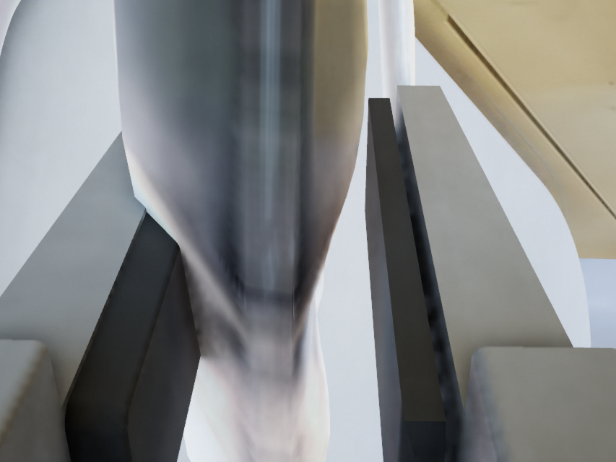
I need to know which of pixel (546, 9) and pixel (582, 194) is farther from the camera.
Pixel (582, 194)
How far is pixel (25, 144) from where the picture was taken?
About 23.0 centimetres
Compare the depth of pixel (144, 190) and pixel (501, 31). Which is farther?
Pixel (501, 31)
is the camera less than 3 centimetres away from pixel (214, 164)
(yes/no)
No
